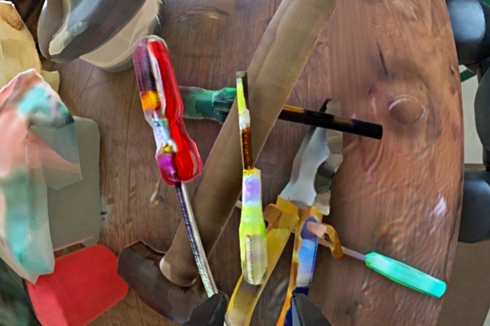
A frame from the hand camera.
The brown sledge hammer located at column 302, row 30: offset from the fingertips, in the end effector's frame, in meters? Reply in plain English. In gripper coordinates, the offset from the fingertips to the brown sledge hammer located at column 302, row 30 is 0.019 m to the right, 0.115 m up and 0.045 m forward.
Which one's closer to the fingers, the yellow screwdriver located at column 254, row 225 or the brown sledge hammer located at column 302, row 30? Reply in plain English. I'd say the yellow screwdriver.
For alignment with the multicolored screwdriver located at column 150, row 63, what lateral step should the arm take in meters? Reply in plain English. Best guess: 0.071 m to the left.
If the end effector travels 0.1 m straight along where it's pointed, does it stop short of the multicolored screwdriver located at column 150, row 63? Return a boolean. false
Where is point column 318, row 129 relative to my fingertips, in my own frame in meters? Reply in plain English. Move the gripper 0.034 m to the right, 0.060 m up and 0.078 m forward.
